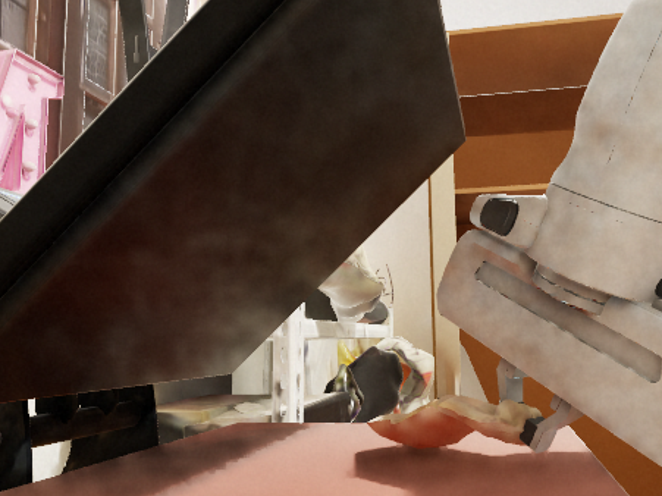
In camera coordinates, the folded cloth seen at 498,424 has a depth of thirty-seven centimetres.
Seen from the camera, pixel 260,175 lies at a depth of thirty-nine centimetres.
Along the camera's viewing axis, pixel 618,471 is one hundred ninety-two centimetres out.
